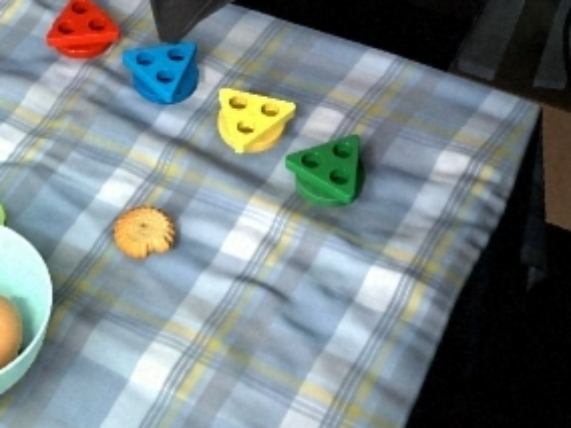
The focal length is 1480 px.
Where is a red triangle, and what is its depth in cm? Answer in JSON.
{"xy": [93, 21], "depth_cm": 104.4}
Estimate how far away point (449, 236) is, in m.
0.920
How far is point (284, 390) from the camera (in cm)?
85.8
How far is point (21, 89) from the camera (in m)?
1.018
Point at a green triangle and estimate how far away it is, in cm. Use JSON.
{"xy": [320, 173], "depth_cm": 94.1}
